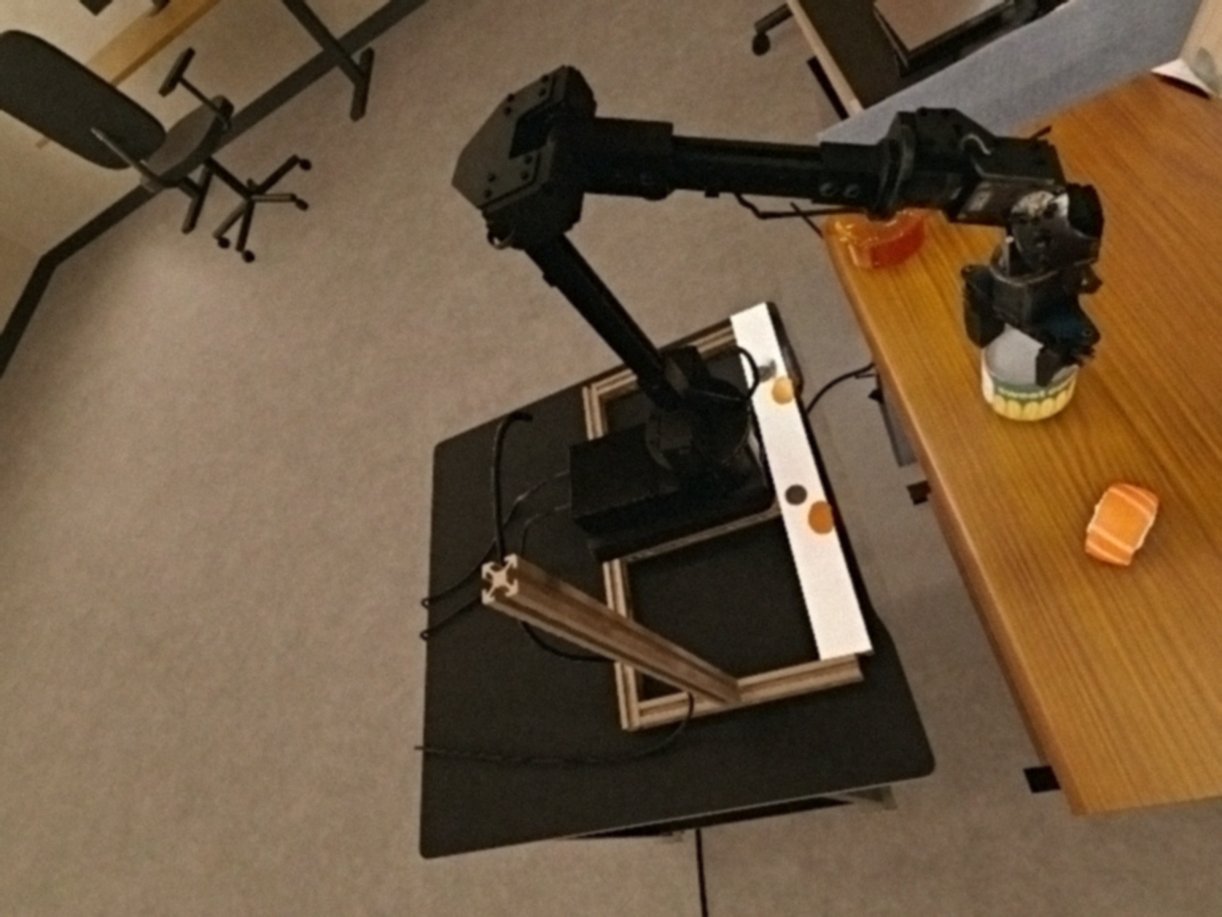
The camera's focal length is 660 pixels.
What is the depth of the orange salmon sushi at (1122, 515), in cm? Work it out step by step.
Actual size ≈ 6.0 cm
Opposite edges: (1101, 560), (1137, 487)
Size in pixels = √((1137 − 1101)² + (560 − 487)²) = 81 px
Depth = focal length × actual size / size in pixels = 660 × 6.0 / 81 = 48.9 cm
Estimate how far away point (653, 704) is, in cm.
61.1
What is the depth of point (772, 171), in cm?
35.5
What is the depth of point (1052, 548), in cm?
50.0
